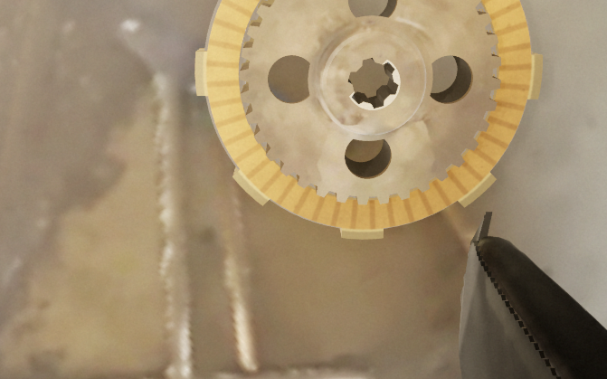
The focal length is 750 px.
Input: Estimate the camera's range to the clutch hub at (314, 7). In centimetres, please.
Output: 25.0
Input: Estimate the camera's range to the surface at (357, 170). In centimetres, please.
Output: 27.7
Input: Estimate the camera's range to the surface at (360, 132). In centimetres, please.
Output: 25.3
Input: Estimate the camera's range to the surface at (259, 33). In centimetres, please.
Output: 25.2
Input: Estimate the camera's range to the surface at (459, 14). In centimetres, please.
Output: 25.1
